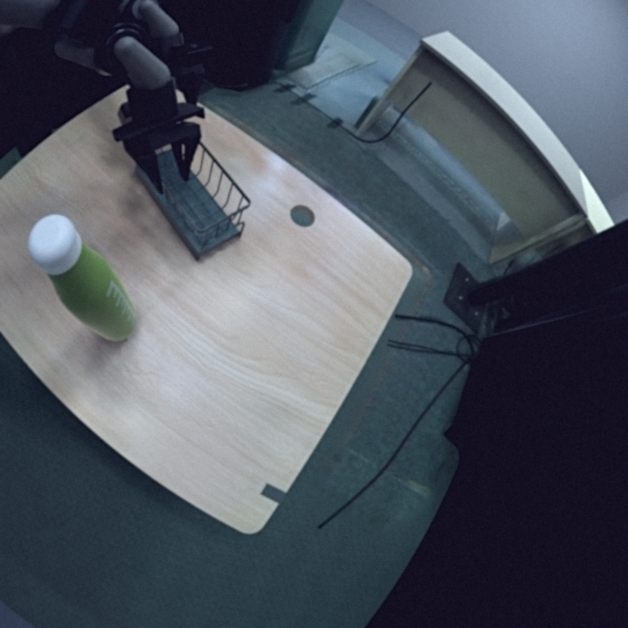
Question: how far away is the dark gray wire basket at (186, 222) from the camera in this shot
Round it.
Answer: 46 cm

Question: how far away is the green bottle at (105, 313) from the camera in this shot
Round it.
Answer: 29 cm

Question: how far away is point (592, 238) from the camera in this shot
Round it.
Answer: 92 cm

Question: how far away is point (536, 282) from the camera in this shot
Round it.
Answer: 124 cm

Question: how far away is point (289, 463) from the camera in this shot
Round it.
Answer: 46 cm

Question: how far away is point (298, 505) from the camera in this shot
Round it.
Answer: 106 cm

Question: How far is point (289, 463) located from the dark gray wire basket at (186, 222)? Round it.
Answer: 41 cm

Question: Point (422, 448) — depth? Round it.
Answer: 132 cm

